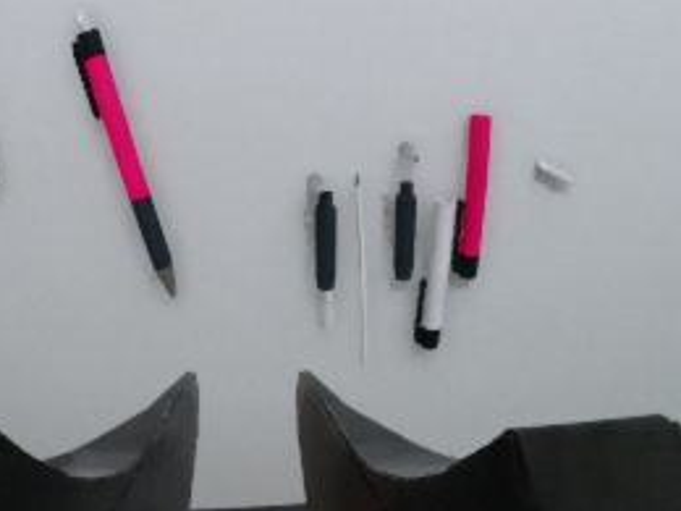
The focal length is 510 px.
**Question:** How far away does point (153, 213) sit from the point where this was shot?
**Answer:** approximately 21.8 cm

**Question:** How far away does the pink pen barrel at (472, 234) sit from the point where this was shot?
**Answer:** approximately 23.9 cm

**Question:** How far away does point (14, 504) sit from the point where this was shot?
**Answer:** approximately 3.0 cm

**Question:** How far away does the white pen barrel at (438, 284) sit from the point where this was shot?
**Answer:** approximately 24.8 cm

**Question:** How far away does point (388, 200) sit from the point where this was shot?
**Answer:** approximately 23.4 cm

